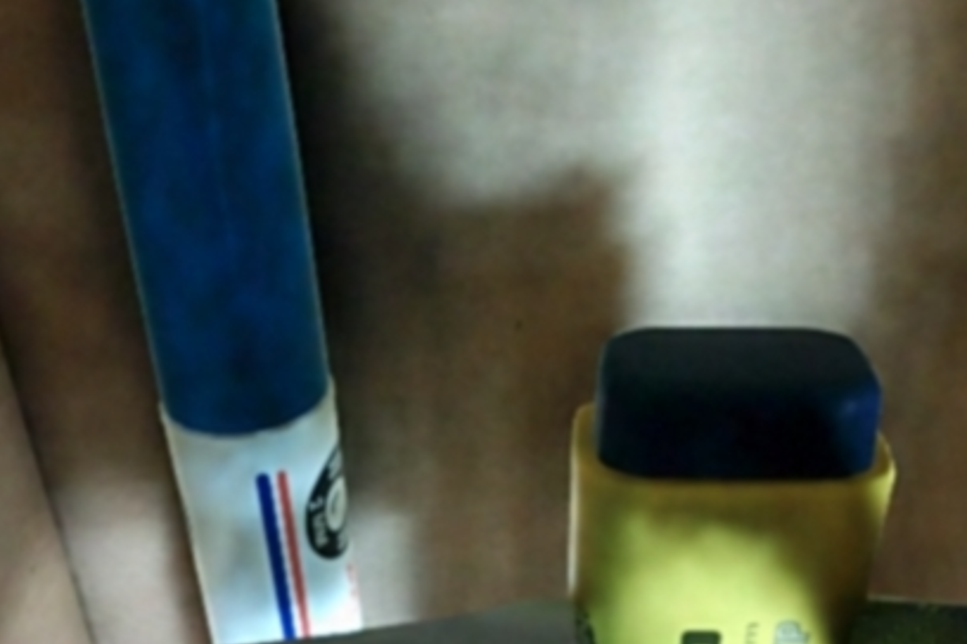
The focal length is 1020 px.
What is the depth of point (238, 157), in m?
0.079
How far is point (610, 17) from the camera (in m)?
0.089
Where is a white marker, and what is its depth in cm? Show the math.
Position in the image: (269, 585)
Edge pixels: (187, 528), (345, 502)
Size in the image = √((345 − 187)² + (528 − 502)²) = 160 px
Physical size ≈ 1.5 cm
Depth = focal length × physical size / size in the image = 1020 × 1.5 / 160 = 9.6 cm
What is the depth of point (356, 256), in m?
0.099
